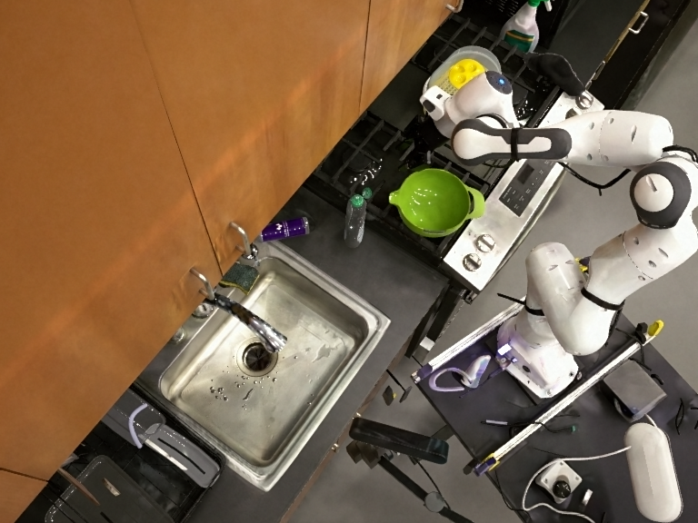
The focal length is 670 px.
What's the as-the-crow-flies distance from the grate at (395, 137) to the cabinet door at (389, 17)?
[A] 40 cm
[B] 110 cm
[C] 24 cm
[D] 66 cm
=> D
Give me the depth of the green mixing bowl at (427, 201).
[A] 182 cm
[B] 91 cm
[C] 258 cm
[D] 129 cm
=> A
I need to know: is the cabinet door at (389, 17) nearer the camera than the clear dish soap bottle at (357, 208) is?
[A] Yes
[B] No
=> A
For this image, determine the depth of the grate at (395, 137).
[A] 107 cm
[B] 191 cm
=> B
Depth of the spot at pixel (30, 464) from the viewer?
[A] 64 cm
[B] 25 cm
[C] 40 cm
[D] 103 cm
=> D
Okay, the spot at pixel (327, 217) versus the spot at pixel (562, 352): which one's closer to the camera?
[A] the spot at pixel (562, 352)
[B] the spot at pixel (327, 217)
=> A
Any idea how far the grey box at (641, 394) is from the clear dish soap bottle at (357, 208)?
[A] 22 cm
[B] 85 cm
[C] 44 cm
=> B
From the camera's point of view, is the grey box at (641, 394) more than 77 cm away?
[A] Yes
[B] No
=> A
